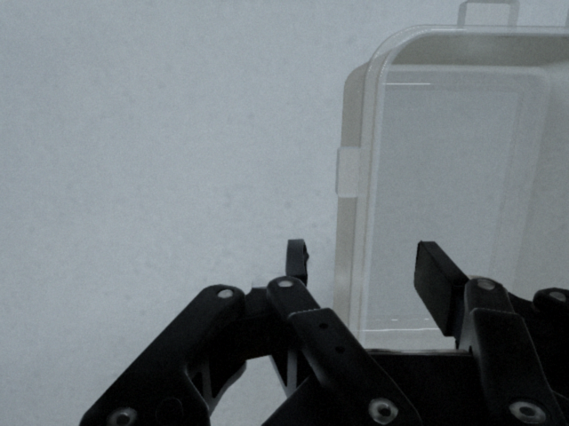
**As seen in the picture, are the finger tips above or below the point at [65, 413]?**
above

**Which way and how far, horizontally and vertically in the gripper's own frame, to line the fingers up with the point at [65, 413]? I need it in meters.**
0.177 to the left; 0.135 down

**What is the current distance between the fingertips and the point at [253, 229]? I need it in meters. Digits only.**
0.078

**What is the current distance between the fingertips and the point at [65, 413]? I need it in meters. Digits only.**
0.227

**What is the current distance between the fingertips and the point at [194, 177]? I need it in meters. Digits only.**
0.103

